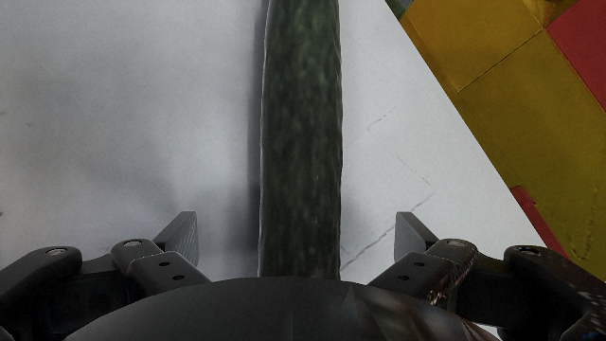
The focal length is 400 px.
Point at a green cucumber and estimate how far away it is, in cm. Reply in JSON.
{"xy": [287, 203], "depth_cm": 16.4}
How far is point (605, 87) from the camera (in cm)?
41.9
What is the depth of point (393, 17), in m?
0.257
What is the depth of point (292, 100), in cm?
17.6
